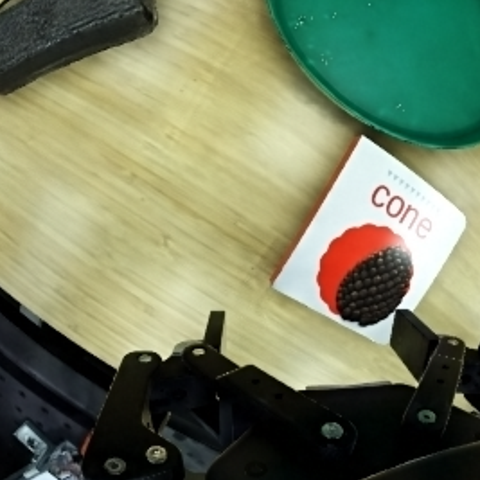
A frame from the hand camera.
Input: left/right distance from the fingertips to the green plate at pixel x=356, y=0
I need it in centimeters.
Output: 3.2 centimeters to the right.
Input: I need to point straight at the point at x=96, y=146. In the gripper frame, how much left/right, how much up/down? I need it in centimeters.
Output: The gripper should go 12.4 centimeters to the left and 9.4 centimeters up.
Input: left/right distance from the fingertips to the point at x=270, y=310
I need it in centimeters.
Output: 1.8 centimeters to the left.
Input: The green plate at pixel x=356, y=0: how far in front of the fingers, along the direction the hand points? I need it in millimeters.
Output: Something like 23 millimeters.
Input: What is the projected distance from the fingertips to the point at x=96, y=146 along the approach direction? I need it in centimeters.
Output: Approximately 3.0 centimeters.
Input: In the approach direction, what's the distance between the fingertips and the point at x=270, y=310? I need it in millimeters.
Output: 32 millimeters.
